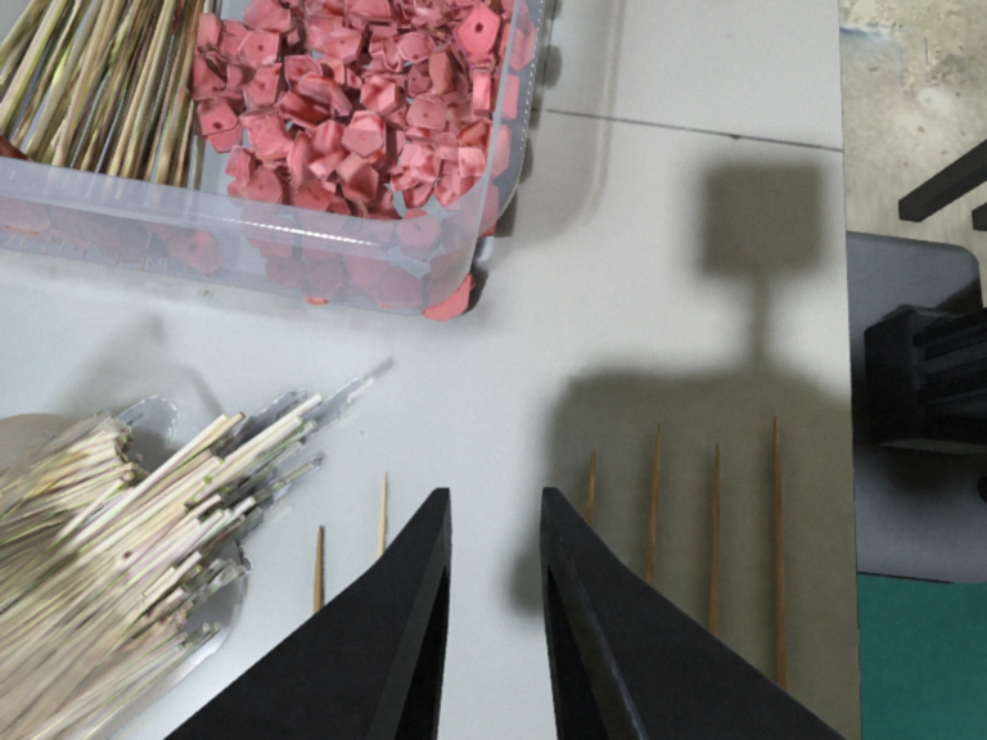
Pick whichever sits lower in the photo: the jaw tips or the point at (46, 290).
the jaw tips
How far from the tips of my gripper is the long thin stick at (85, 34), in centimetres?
24.7
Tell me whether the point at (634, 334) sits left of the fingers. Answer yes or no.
no
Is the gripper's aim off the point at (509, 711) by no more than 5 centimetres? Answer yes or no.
no
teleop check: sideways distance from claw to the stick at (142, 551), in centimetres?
left 10.7
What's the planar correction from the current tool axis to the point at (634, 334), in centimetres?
right 5.6 / down 1.7
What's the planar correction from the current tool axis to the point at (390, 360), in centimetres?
left 4.0 / down 2.2
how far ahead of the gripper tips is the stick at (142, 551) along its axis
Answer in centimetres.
4.0
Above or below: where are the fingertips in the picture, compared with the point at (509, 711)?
above
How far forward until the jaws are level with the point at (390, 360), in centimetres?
10.7
